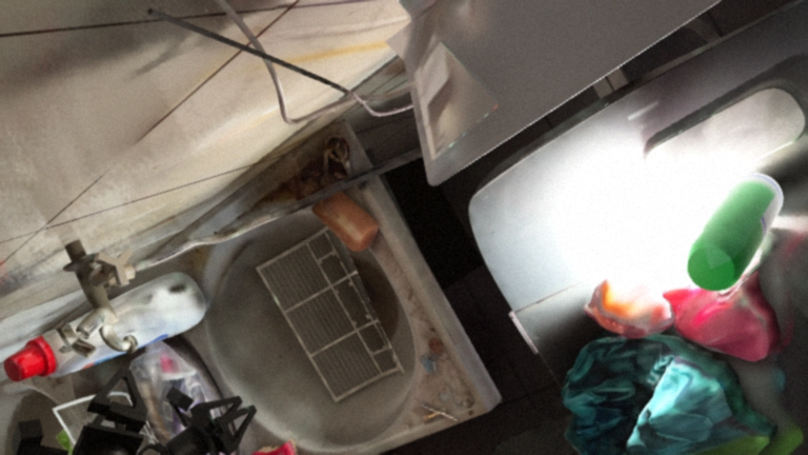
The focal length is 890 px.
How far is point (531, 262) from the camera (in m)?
1.193
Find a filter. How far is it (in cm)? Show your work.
Location: (312, 265)
Edges: (294, 246), (374, 381)
Apparent size = sqrt((374 - 294)**2 + (381 - 246)**2) = 157 px
Actual size ~ 29.3 cm
Distance from the camera = focal length * actual size / apparent size = 890 * 29.3 / 157 = 166.1 cm
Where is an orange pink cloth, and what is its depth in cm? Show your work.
Location: (611, 304)
Edges: (593, 292), (672, 306)
Apparent size = sqrt((672 - 593)**2 + (306 - 292)**2) = 80 px
Actual size ~ 10.0 cm
Distance from the camera = focal length * actual size / apparent size = 890 * 10.0 / 80 = 111.2 cm
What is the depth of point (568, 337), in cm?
121.4
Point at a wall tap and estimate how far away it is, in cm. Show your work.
Location: (105, 321)
Edges: (73, 241), (110, 348)
Apparent size = sqrt((110 - 73)**2 + (348 - 241)**2) = 113 px
Actual size ~ 15.3 cm
Distance from the camera = focal length * actual size / apparent size = 890 * 15.3 / 113 = 120.5 cm
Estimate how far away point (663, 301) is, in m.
1.094
